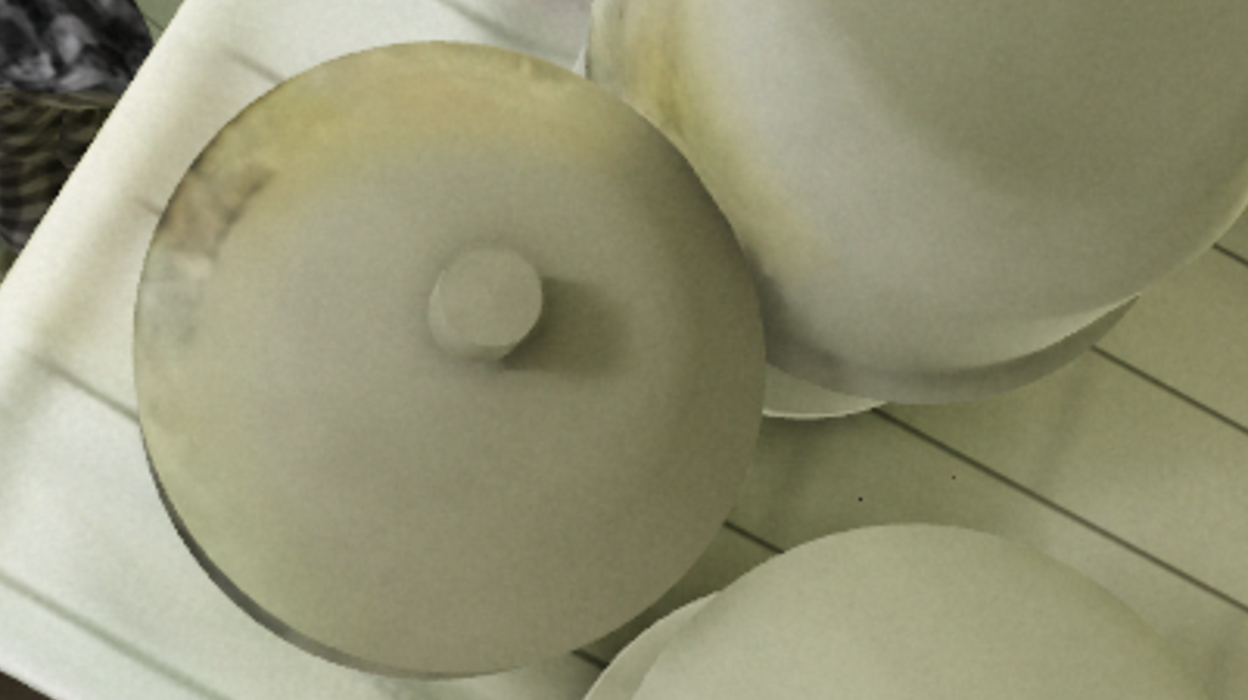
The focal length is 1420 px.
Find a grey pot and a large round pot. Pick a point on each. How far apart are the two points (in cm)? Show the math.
Grey pot: at (340, 365), depth ≈ 39.0 cm
Large round pot: at (1044, 119), depth ≈ 40.3 cm
Gap in the image plane ≈ 21.1 cm
Depth gap = 40.3 − 39.0 = 1.3 cm
Total distance = √(gap in the image plane² + depth gap²) = √(21.1² + 1.3²) = 21.1 cm
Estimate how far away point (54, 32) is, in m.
0.592
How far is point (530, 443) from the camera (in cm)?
39.4
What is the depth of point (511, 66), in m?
0.440
